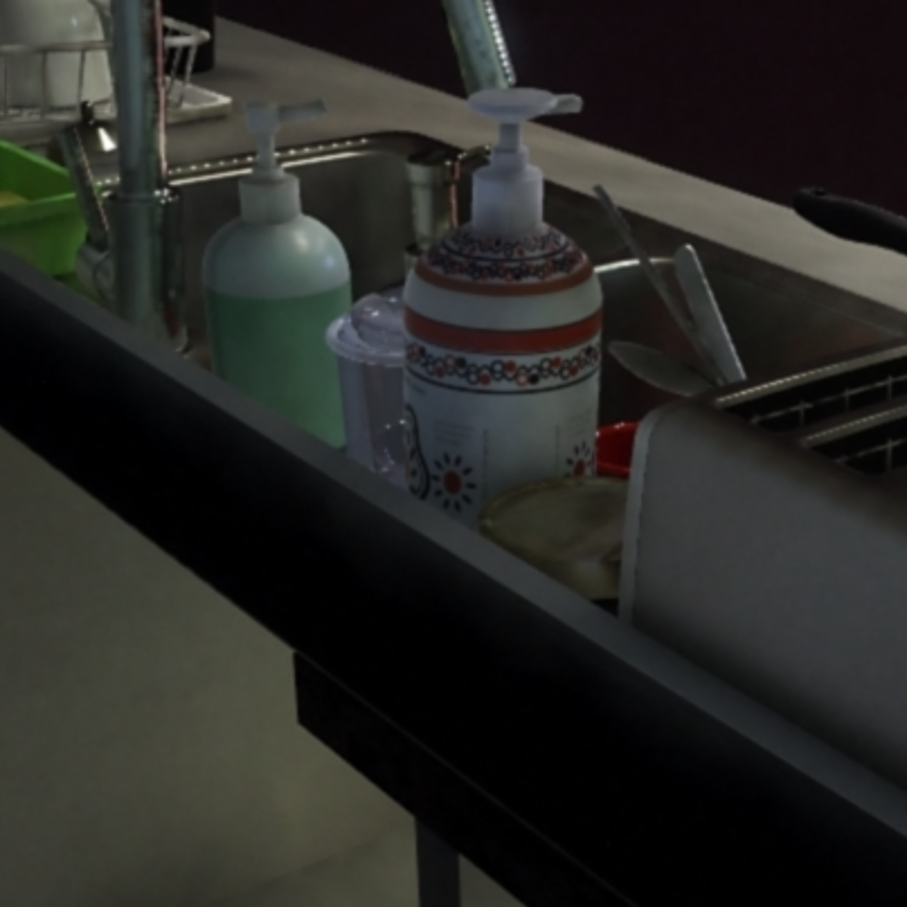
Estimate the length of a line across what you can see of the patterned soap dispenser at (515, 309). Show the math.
True size: about 8.5 cm
Edge pixels: (403, 309), (600, 309)
Size in the image = 600 - 403 = 197 px
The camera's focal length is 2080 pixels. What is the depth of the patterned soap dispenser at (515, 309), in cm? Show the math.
Distance = focal length * true size / size in the image = 2080 * 8.5 / 197 = 89.7 cm
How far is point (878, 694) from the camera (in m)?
0.67
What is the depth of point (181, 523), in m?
1.02
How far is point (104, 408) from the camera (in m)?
1.07
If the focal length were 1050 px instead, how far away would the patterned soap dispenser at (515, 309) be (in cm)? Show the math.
Distance = focal length * true size / size in the image = 1050 * 8.5 / 197 = 45.3 cm
